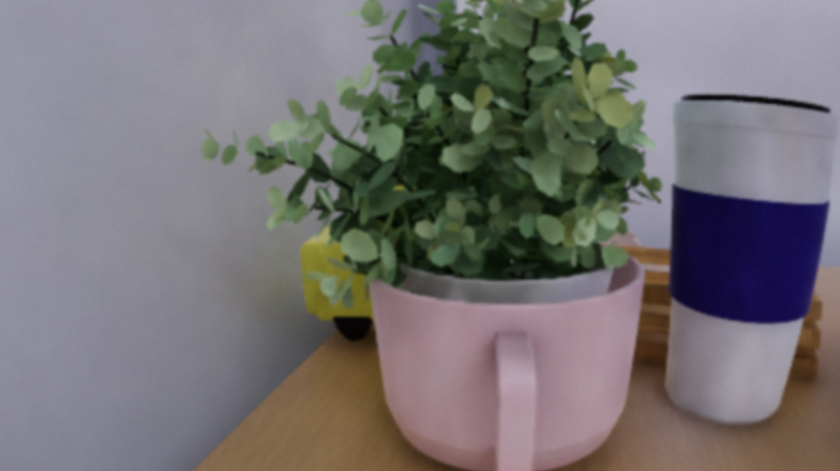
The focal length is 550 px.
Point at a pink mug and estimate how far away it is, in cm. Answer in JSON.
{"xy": [452, 405], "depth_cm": 21.0}
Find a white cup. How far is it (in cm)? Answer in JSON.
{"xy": [729, 244], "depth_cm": 22.5}
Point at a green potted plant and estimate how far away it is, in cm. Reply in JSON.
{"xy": [475, 221], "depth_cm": 20.0}
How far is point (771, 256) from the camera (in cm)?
21.8
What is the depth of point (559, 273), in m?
0.22
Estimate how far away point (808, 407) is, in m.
0.26
